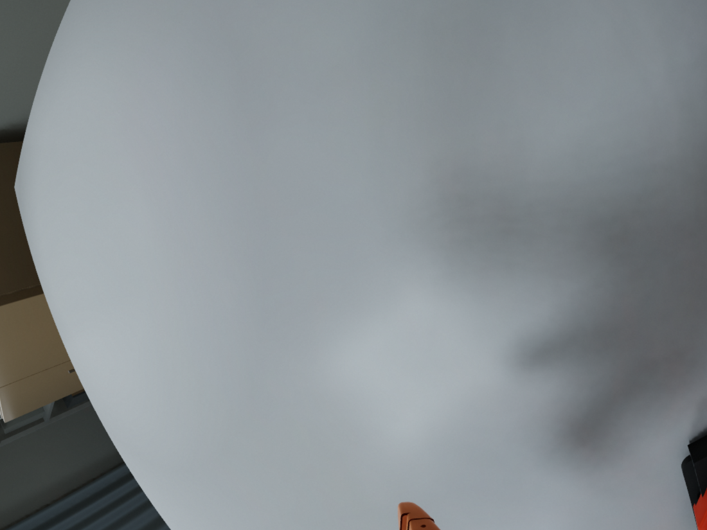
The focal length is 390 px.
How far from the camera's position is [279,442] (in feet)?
0.775

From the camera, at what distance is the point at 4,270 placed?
0.541 m

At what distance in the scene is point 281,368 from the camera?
21.9 centimetres

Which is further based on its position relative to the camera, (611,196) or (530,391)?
(530,391)

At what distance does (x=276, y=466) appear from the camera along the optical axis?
0.245 m

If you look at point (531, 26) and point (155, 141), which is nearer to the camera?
point (531, 26)

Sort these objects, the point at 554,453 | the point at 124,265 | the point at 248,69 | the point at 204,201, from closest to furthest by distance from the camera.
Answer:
the point at 554,453 < the point at 248,69 < the point at 204,201 < the point at 124,265

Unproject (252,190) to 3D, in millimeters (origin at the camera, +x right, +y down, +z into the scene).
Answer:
(-55, -40, 203)

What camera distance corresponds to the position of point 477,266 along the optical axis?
0.153 meters

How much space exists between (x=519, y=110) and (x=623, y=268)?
0.072 metres

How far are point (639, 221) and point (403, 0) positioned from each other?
0.133 meters

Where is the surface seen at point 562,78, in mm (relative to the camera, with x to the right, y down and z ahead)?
(79, -70, 121)

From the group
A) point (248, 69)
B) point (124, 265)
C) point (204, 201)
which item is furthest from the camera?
point (124, 265)

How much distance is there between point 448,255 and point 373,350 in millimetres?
61

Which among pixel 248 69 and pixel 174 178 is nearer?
pixel 248 69

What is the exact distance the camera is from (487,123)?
13.9 cm

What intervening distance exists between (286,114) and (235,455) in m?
0.245

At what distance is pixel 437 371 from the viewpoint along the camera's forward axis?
171 mm

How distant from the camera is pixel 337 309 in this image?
0.191 m

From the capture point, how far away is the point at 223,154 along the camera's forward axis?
209 millimetres

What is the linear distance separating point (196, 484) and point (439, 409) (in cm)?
28.1

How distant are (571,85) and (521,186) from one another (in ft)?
0.148

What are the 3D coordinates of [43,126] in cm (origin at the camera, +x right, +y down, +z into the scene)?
(-39.0, -17.6, 36.1)
